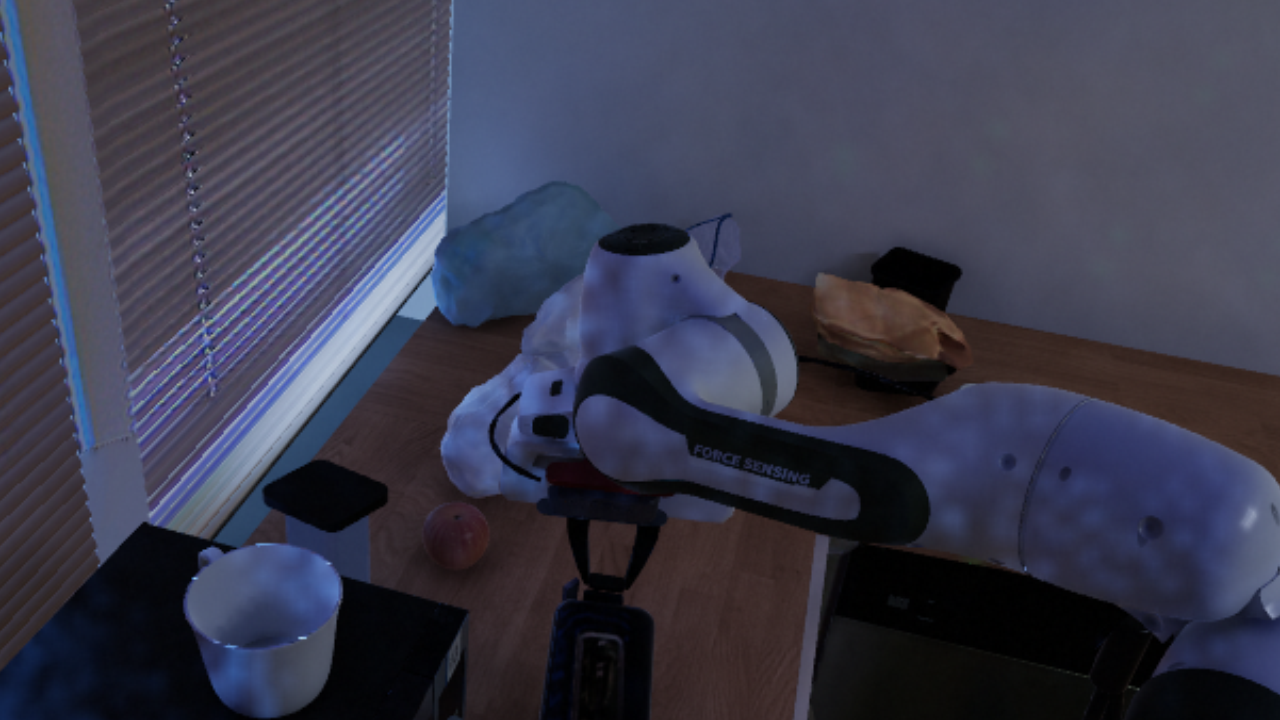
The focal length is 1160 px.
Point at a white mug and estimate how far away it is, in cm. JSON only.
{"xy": [252, 625], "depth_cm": 86.1}
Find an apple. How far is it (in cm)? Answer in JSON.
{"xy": [452, 529], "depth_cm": 128.7}
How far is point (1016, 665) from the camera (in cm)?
156.7
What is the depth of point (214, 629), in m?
0.830
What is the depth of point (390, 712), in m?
0.826
